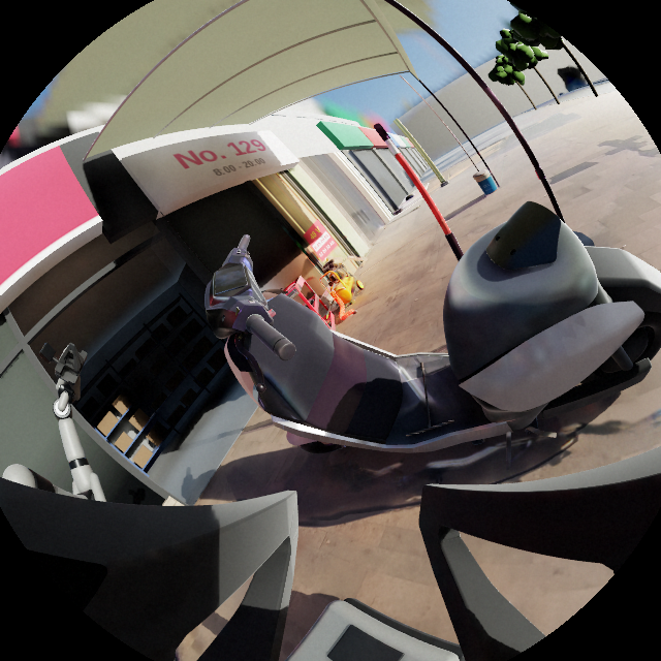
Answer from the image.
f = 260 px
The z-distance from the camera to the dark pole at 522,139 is 74.1cm.
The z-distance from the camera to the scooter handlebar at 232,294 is 57.2cm.
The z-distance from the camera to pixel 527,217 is 36.3cm.
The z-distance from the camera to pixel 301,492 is 130.0cm.
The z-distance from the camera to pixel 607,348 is 29.6cm.
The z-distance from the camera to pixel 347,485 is 114.0cm.
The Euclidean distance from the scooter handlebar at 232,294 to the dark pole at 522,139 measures 141.3cm.
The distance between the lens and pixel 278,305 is 80.4cm.
